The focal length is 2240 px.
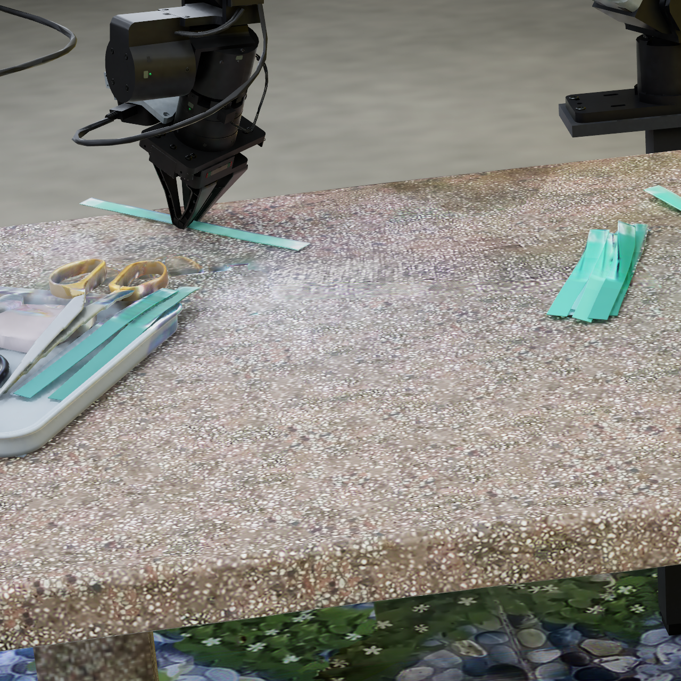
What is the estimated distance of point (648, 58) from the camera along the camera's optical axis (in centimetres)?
219.4

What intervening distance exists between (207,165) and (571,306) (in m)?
0.374

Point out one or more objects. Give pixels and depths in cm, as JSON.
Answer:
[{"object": "green strips", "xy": [613, 281], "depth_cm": 181.9}, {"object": "gold handled scissors", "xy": [54, 335], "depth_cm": 175.5}, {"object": "teal green strip", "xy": [279, 243], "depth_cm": 198.1}]

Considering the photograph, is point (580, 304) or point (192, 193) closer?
point (580, 304)

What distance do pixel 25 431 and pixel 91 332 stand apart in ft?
0.670

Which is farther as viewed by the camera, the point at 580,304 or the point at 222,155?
the point at 222,155

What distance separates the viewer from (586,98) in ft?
7.358

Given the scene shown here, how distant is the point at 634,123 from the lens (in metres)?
2.197

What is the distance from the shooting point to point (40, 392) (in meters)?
1.712

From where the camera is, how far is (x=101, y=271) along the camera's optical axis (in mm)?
1883

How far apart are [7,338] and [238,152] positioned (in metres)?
0.315

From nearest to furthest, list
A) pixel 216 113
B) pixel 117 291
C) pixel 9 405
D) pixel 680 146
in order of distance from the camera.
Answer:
pixel 9 405
pixel 117 291
pixel 216 113
pixel 680 146

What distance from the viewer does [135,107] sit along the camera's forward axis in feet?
6.637

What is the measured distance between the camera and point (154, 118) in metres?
2.026

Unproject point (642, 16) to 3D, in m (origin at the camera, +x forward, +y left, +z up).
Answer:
(2.142, -0.289, 0.310)

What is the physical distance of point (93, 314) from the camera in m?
1.788

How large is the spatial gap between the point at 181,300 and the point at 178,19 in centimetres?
25.1

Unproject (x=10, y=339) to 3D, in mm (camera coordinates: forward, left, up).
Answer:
(1791, 263, 1)
